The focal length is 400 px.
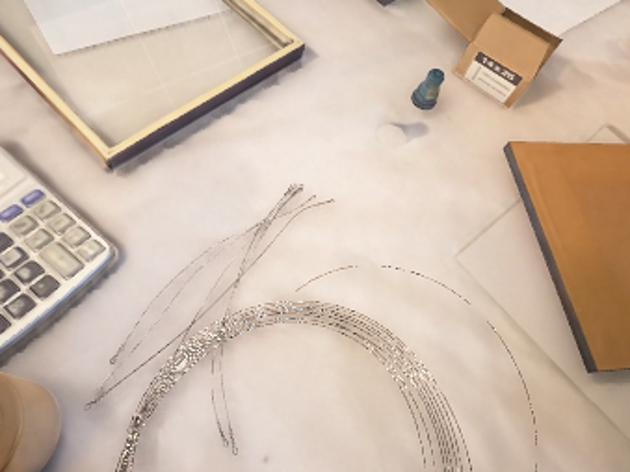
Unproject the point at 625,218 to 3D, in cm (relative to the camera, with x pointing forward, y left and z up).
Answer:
(36.8, -28.8, 1.7)

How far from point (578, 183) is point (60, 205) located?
1.447ft

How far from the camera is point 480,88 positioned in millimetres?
431

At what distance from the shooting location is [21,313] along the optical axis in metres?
0.26

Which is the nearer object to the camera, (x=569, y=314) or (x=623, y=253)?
(x=569, y=314)

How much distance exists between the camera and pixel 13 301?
10.16 inches

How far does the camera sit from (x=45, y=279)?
26.7 cm

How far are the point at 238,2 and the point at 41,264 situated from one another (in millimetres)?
311

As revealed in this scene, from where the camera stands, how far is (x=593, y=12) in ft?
1.74

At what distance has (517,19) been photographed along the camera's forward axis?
440mm

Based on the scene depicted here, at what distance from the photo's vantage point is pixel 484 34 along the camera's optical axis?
0.39m

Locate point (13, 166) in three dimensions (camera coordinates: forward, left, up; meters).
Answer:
(0.294, 0.216, 0.050)

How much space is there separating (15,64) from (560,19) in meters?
0.60

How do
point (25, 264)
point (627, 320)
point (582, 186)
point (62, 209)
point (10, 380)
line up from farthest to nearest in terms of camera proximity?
point (582, 186), point (627, 320), point (62, 209), point (25, 264), point (10, 380)

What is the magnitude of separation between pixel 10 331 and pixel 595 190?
18.91 inches

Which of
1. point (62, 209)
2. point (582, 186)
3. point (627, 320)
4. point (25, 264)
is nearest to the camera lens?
point (25, 264)

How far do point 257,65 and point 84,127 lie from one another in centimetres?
15.4

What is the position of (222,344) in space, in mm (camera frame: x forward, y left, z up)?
(275, 62, -73)

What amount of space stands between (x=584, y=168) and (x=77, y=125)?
452 millimetres

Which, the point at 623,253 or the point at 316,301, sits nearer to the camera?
the point at 316,301

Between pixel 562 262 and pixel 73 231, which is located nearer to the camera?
pixel 73 231

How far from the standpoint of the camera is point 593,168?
390 mm

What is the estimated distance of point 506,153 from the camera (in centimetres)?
39.2
